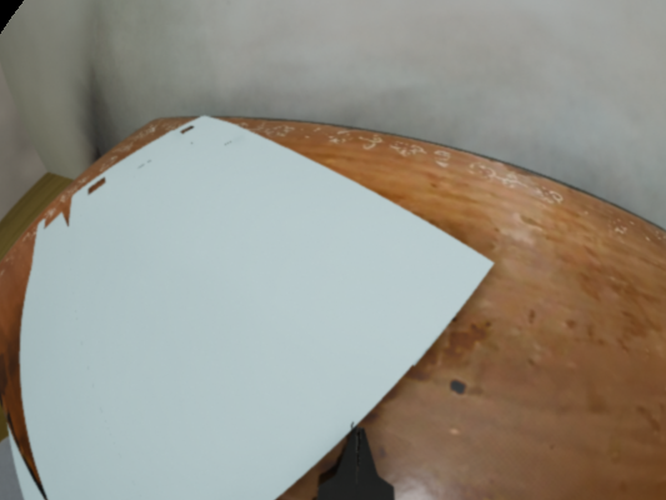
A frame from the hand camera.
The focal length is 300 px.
Could you work out how far sideways the hand needs to shift to line up with the surface at [412, 395]? Answer: right by 2.5 cm
sideways and vertical correction to aim the gripper at the surface at [512, 293]? Answer: right by 9.2 cm, then up by 3.4 cm
How far is the surface at [221, 296] from the end effector fingertips? Answer: around 9.9 cm
